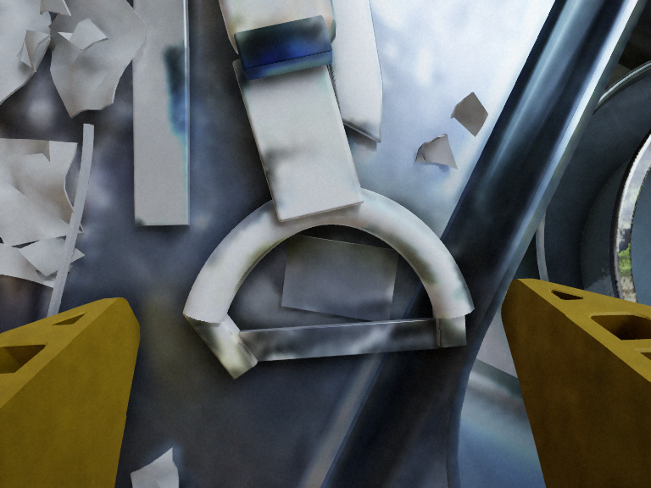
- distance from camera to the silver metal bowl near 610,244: 18 cm.
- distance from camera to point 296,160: 8 cm.
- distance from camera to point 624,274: 18 cm.
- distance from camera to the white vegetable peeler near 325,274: 10 cm.
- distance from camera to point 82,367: 8 cm.
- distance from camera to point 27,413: 6 cm.
